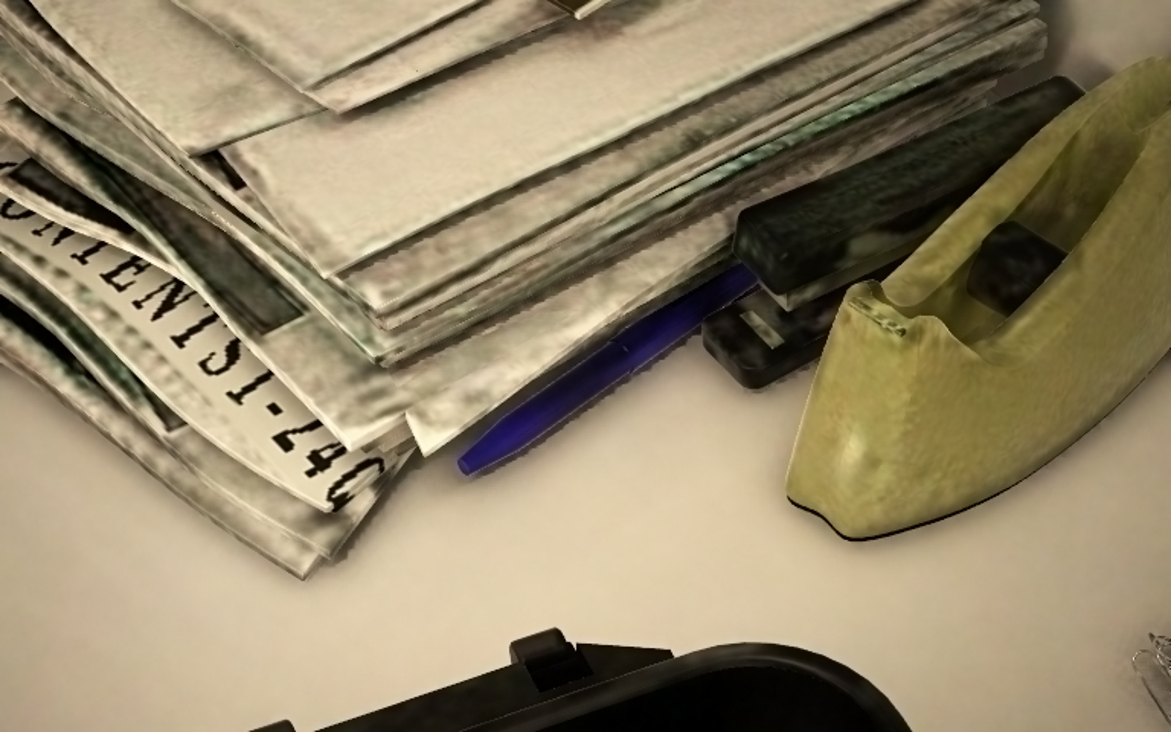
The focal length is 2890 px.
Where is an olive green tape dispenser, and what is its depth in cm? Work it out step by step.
Position in the image: (1074, 206)
Edge pixels: (937, 229), (1097, 422)
Apparent span = sqrt((1097 - 937)**2 + (422 - 229)**2) = 251 px
Real span ~ 8.0 cm
Depth = focal length * real span / apparent span = 2890 * 8.0 / 251 = 92.1 cm
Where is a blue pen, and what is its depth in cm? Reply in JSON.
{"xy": [590, 378], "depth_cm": 92.1}
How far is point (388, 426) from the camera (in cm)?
87.0
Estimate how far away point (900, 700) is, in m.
0.843
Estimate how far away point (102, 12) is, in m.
0.929
